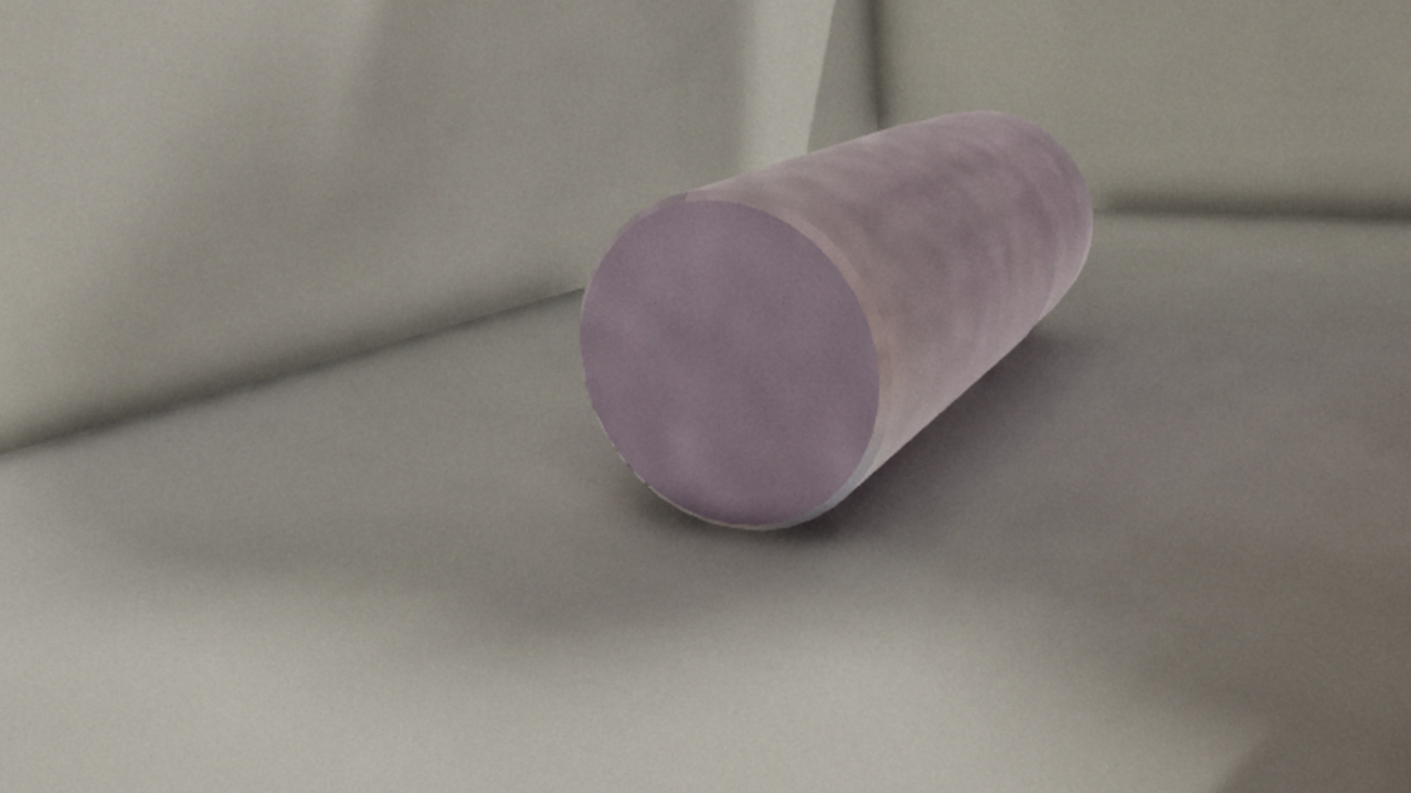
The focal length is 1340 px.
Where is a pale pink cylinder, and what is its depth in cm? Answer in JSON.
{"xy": [836, 302], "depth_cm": 13.6}
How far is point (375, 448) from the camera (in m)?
0.19
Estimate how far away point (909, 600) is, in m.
0.13
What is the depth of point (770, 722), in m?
0.11
